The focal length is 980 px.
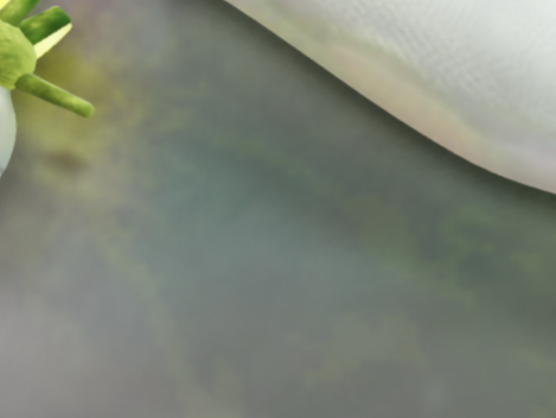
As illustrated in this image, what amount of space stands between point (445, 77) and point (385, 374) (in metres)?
0.087

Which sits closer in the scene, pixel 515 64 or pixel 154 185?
pixel 515 64

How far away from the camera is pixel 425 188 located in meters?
0.299

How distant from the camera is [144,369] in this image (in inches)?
11.18

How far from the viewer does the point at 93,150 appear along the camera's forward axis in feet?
0.980

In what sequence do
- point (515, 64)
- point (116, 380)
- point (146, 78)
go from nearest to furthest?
point (515, 64) < point (116, 380) < point (146, 78)

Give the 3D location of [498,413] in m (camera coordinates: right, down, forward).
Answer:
(0.064, 0.059, 0.285)

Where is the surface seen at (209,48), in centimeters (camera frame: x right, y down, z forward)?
(-2.2, -5.1, 30.8)

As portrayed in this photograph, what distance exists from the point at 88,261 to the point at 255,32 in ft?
0.292

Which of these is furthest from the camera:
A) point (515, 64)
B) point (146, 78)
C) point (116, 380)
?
point (146, 78)

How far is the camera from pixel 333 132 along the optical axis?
303 millimetres

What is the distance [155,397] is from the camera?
28.2cm

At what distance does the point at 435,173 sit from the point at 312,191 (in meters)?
0.038

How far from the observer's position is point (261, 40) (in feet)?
1.013

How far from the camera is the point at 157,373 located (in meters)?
0.284

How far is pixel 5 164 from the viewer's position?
0.887 feet

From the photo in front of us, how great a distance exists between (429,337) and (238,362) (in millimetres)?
57

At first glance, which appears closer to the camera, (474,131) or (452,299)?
(474,131)

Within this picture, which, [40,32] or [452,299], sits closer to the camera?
[40,32]

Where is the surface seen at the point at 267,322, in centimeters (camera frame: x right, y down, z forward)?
(-0.3, 3.3, 28.8)

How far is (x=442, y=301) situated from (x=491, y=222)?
29 millimetres

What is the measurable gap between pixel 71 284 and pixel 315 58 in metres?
0.098

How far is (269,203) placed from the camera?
297 millimetres
